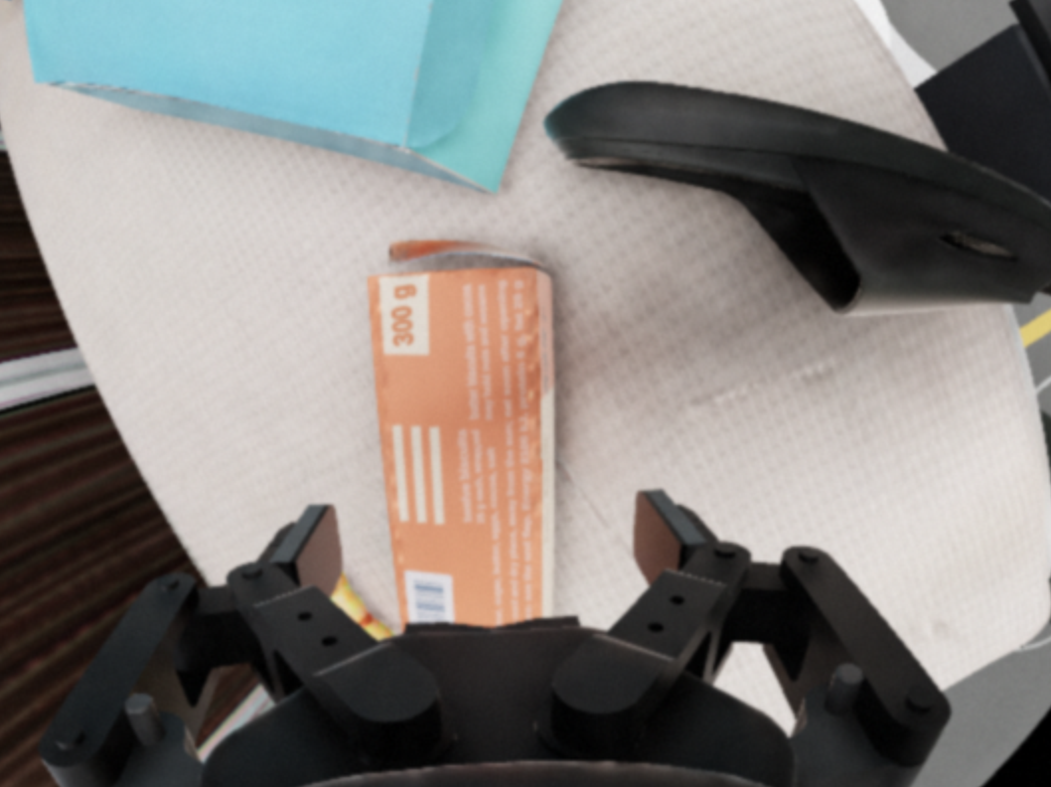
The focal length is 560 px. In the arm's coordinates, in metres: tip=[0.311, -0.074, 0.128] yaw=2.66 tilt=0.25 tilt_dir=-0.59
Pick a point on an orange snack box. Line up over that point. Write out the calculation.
Orange snack box: at (481, 473)
Spot straight below the gripper: (537, 431)
Error right in the picture ≈ -0.028 m
Error up in the picture ≈ -0.022 m
Picture right, in the arm's axes = (cos(yaw), sin(yaw)) = (cos(2.66), sin(2.66)) = (-0.886, 0.463)
Picture up, in the arm's axes = (-sin(yaw), cos(yaw)) = (-0.463, -0.886)
Move = error right · picture right + error up · picture up = -0.028 · (-0.886, 0.463) + (-0.022) · (-0.463, -0.886) = (0.035, 0.007) m
Target = tip + move = (0.311, -0.074) + (0.035, 0.007) = (0.346, -0.067) m
Distance to move = √(0.035² + 0.007²) = 0.036 m
Lined up already (within 0.02 m)? 0.036 ≥ 0.02, so no
